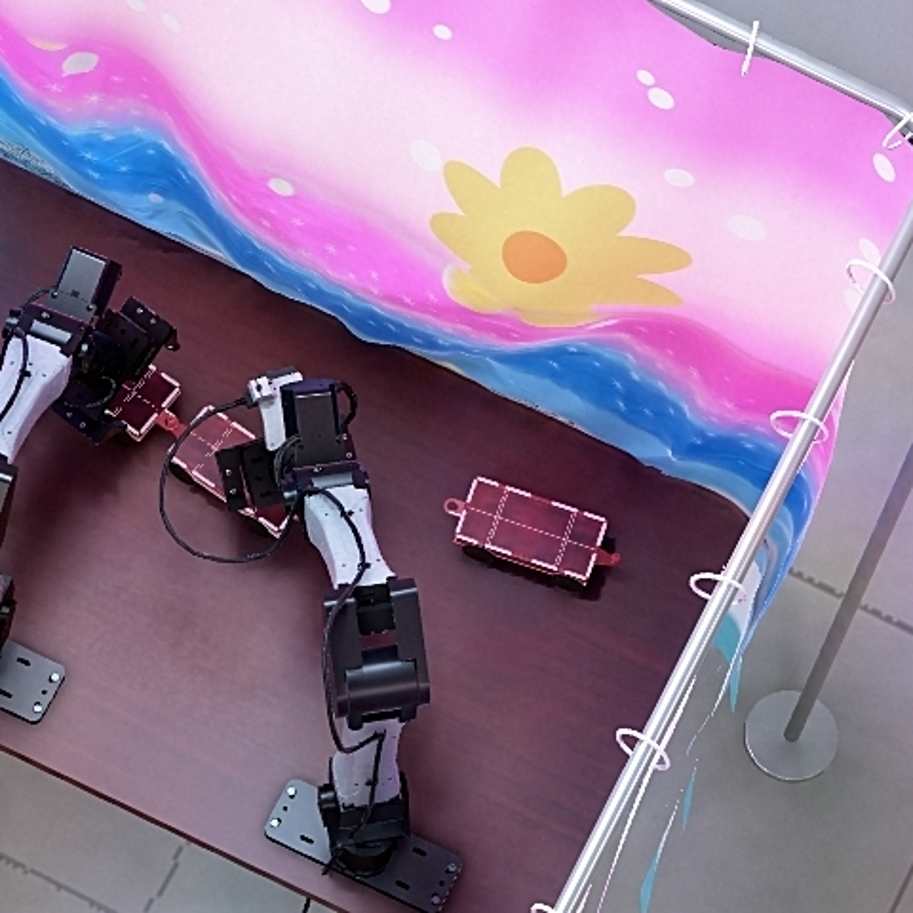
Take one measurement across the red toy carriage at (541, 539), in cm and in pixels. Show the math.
Actual size ≈ 19.5 cm
Opposite edges: (443, 507), (617, 564)
Size in pixels = √((617 − 443)² + (564 − 507)²) = 183 px
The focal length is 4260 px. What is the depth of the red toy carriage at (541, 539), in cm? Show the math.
Depth = focal length × actual size / size in pixels = 4260 × 19.5 / 183 = 453.9 cm
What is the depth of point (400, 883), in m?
4.397
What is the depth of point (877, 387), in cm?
551.2
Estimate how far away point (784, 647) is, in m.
5.352
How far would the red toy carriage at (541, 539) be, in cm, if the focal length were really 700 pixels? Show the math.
Depth = focal length × actual size / size in pixels = 700 × 19.5 / 183 = 74.6 cm
